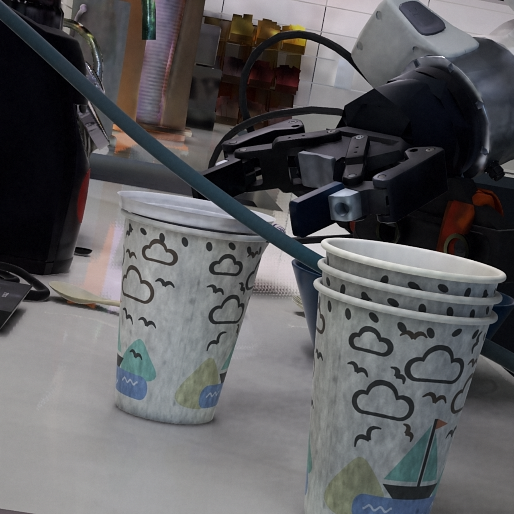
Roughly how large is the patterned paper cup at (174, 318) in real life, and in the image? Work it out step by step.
Real size ≈ 11.5 cm
Edges: (154, 420), (192, 228)
Size in the image = √((192 − 154)² + (420 − 228)²) = 196 px
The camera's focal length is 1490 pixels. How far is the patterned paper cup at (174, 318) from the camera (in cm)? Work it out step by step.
Depth = focal length × real size / size in the image = 1490 × 11.5 / 196 = 87.4 cm
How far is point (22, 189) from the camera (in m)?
1.27
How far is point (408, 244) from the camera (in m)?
1.00
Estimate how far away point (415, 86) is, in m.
0.93
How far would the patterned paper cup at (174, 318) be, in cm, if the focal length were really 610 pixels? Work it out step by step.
Depth = focal length × real size / size in the image = 610 × 11.5 / 196 = 35.8 cm
